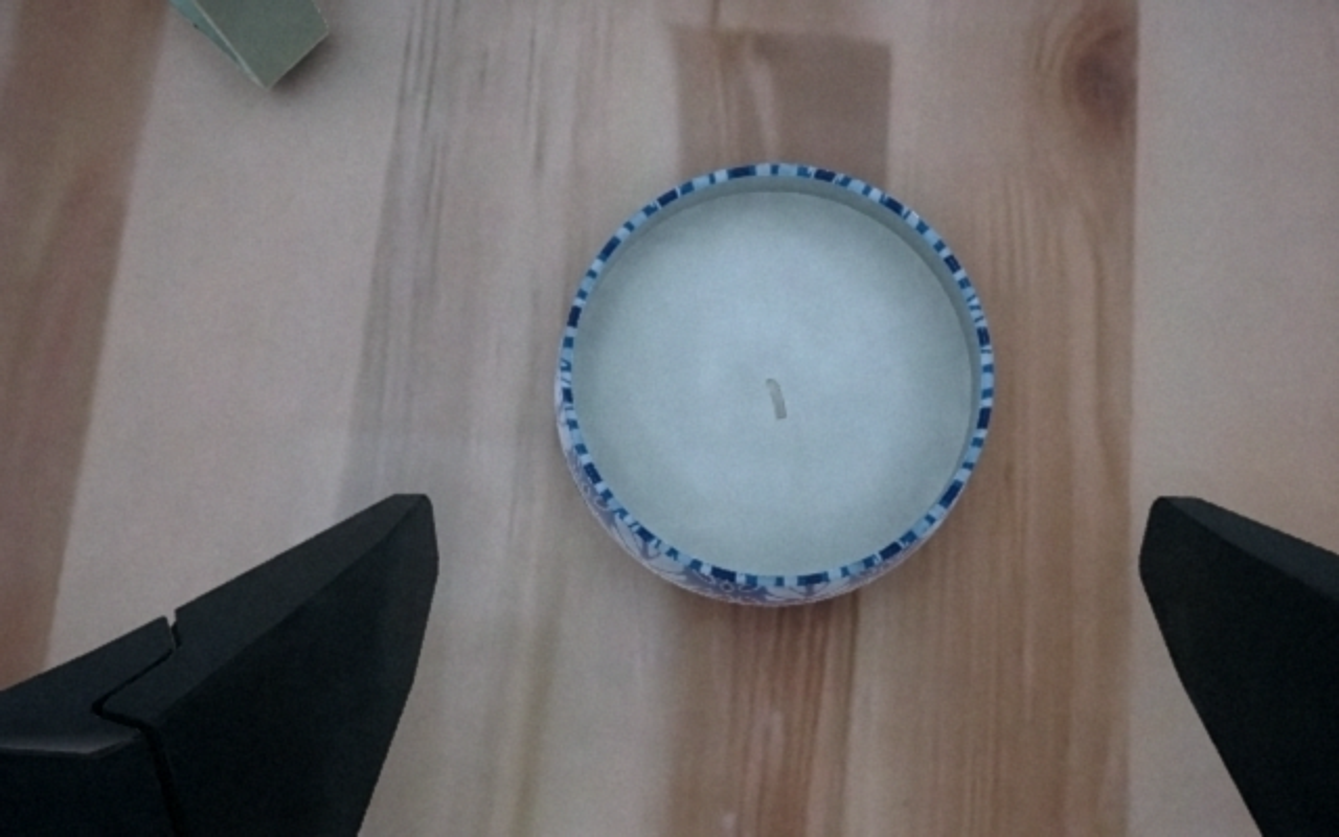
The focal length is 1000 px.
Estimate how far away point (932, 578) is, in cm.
16.3
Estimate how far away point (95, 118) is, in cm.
17.9
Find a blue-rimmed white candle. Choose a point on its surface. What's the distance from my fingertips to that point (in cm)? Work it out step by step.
Where the fingertips would meet: pixel (782, 545), depth: about 11.6 cm
Blue-rimmed white candle: pixel (796, 375), depth: about 14.1 cm
Forward = object depth - fingertip depth = 14.1 - 11.6 = 2.5 cm
Right of the fingertips: about 0.5 cm
Down from the fingertips: about -2.1 cm
Distance = sqrt(forward^2 + right^2 + down^2) = sqrt(2.5^2 + 0.5^2 + (-2.1)^2) = 3.3 cm
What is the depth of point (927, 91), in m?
0.177
